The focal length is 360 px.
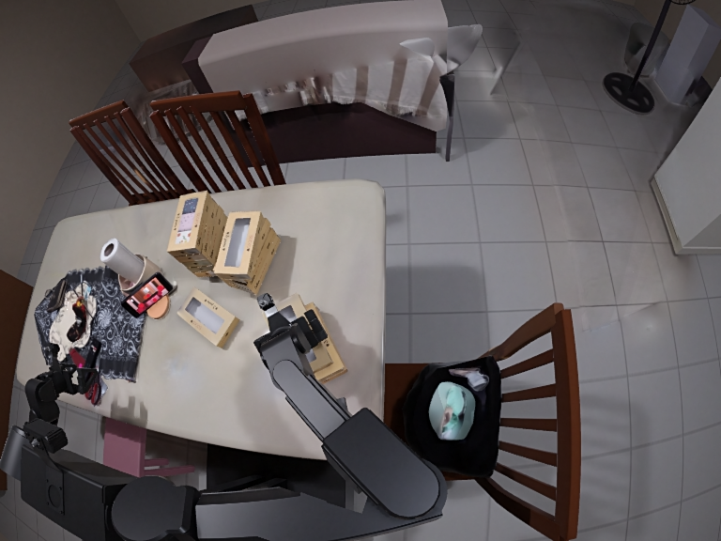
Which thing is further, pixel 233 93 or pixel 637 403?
pixel 637 403

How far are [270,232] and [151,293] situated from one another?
0.429m

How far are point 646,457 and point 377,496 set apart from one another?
171.3cm

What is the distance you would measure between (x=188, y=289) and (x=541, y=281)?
1.558 metres

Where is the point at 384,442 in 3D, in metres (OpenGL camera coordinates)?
(0.031, -0.225, -0.430)

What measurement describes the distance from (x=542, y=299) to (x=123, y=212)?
1910mm

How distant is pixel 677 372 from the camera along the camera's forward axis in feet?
4.271

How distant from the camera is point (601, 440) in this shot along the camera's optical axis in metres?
1.273

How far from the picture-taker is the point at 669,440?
1.177 m

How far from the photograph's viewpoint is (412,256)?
5.849ft

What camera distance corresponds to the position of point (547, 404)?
4.583 ft

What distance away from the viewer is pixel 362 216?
1.012 m

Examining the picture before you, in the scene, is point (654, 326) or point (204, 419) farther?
point (654, 326)

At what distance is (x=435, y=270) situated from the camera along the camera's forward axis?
5.694 ft

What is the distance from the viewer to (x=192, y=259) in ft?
2.965

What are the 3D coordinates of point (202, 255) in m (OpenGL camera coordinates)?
(-0.421, 0.039, -0.888)

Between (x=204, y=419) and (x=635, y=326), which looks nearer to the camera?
(x=204, y=419)
